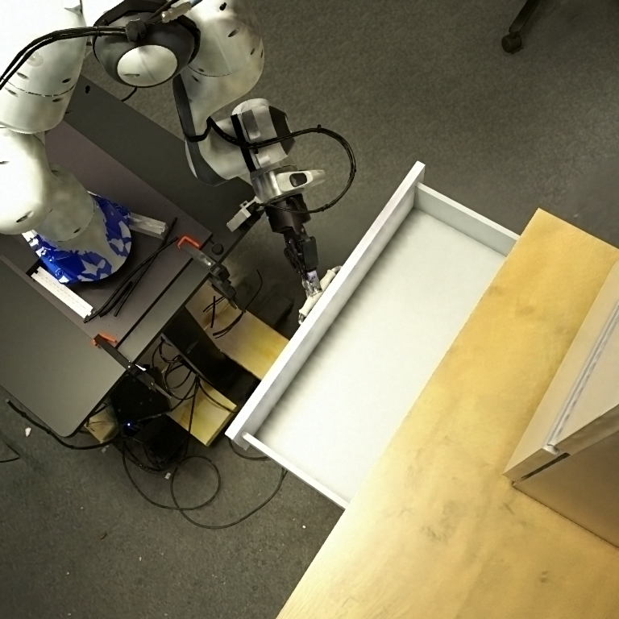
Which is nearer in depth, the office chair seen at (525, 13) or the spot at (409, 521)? the spot at (409, 521)
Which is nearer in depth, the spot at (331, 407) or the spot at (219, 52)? the spot at (219, 52)
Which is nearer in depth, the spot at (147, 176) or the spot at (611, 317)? the spot at (611, 317)
